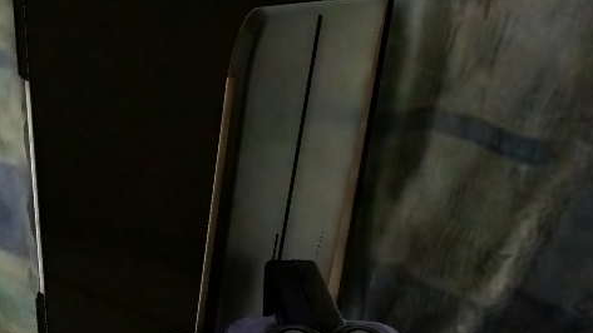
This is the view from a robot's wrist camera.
wrist-cam end effector alignment to the spot at pixel (515, 5): right 0.11m, up 0.06m
fingertip-to-spot at pixel (182, 114) distance: 0.24m
the spot at pixel (133, 127) L/R of the jaws: left
distance from camera to the spot at pixel (515, 5): 0.28m
